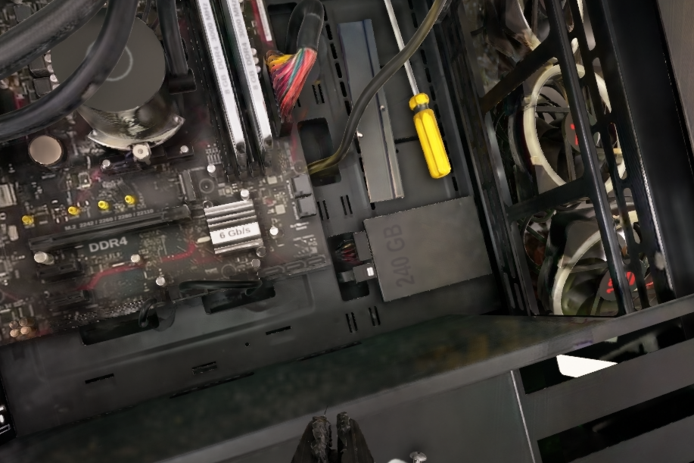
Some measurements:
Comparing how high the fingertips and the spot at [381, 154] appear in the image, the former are lower.
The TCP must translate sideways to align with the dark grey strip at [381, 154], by 39 millimetres right.
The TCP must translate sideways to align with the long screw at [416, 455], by 33 millimetres right.
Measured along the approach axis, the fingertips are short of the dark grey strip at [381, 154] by 286 millimetres.
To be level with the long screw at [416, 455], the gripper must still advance 32 millimetres.
